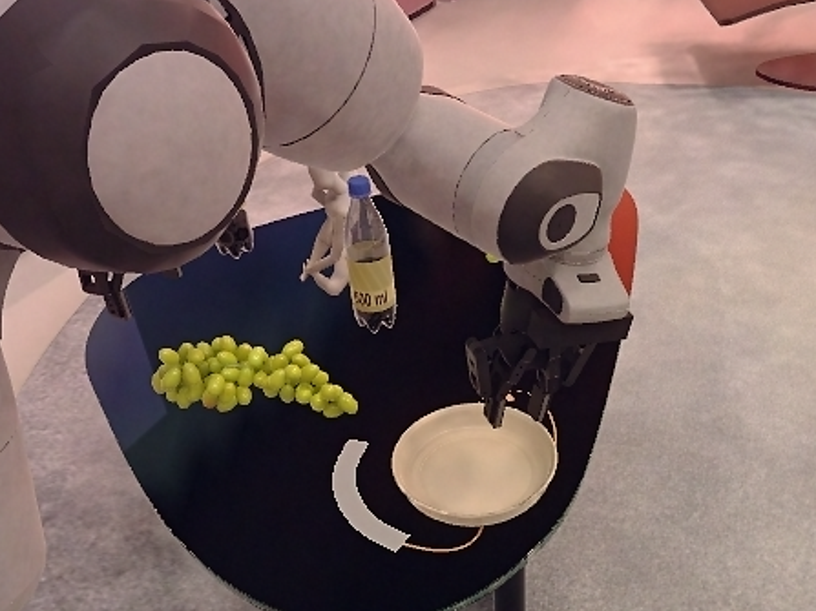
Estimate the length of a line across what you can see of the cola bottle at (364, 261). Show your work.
Real size ≈ 6.1 cm
Opposite edges: (346, 264), (390, 258)
Apparent size = sqrt((390 - 346)^2 + (264 - 258)^2) = 44 px
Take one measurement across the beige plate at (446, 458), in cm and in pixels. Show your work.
Real size ≈ 19.5 cm
Opposite edges: (392, 465), (556, 465)
Apparent size = 556 - 392 = 164 px
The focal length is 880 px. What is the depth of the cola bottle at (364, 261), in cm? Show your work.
Distance = focal length * real size / apparent size = 880 * 6.1 / 44 = 122.0 cm
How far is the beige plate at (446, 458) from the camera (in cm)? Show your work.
Distance = focal length * real size / apparent size = 880 * 19.5 / 164 = 104.6 cm
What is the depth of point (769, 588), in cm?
140.6
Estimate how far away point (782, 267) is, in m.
2.176
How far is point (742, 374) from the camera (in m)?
1.839
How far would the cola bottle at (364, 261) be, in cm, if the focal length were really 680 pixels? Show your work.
Distance = focal length * real size / apparent size = 680 * 6.1 / 44 = 94.3 cm
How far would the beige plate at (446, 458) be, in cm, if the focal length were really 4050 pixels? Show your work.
Distance = focal length * real size / apparent size = 4050 * 19.5 / 164 = 481.6 cm
